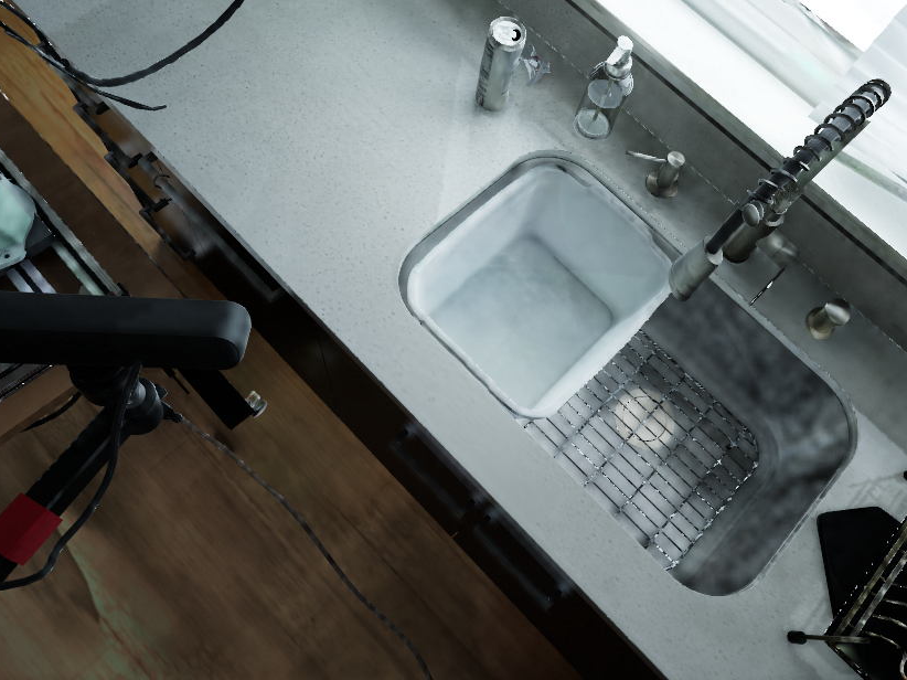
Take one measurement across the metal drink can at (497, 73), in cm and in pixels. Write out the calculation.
Real size: about 15.6 cm
Opposite edges: (488, 111), (511, 17)
Size in pixels = sqrt((511 - 488)^2 + (111 - 17)^2) = 97 px
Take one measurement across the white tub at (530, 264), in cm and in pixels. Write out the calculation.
Real size: about 31.8 cm
Opposite edges: (471, 214), (613, 356)
Size in pixels = sqrt((613 - 471)^2 + (356 - 214)^2) = 201 px
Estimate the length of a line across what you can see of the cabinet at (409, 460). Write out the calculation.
Real size: about 40.1 cm
Opposite edges: (327, 373), (466, 520)
Size in pixels = sqrt((466 - 327)^2 + (520 - 373)^2) = 202 px
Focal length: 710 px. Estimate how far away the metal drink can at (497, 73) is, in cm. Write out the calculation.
Depth = focal length * real size / size in pixels = 710 * 15.6 / 97 = 114.2 cm
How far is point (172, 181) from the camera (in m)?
1.27
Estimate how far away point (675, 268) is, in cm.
85.6
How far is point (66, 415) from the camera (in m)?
1.79
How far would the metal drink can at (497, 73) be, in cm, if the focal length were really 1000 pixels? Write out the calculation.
Depth = focal length * real size / size in pixels = 1000 * 15.6 / 97 = 160.8 cm
